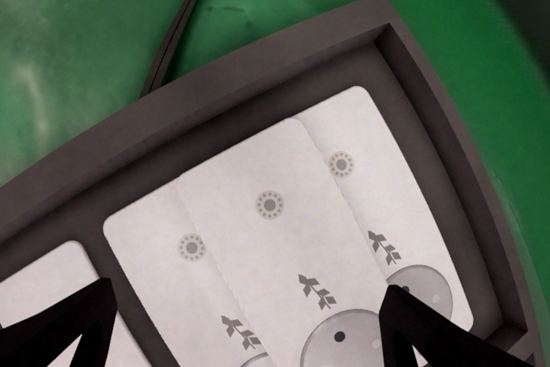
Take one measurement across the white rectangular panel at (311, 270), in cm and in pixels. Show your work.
Physical size: about 7.1 cm
Edges: (241, 309), (366, 240)
Apparent size = sqrt((366 - 241)^2 + (309 - 240)^2) = 143 px
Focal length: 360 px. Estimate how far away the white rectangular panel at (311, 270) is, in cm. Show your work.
Depth = focal length * physical size / apparent size = 360 * 7.1 / 143 = 17.9 cm
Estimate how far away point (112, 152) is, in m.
0.153
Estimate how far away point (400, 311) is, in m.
0.093
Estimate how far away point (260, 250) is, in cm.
17.2
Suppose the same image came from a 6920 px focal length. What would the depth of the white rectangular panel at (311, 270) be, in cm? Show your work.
Depth = focal length * physical size / apparent size = 6920 * 7.1 / 143 = 343.6 cm
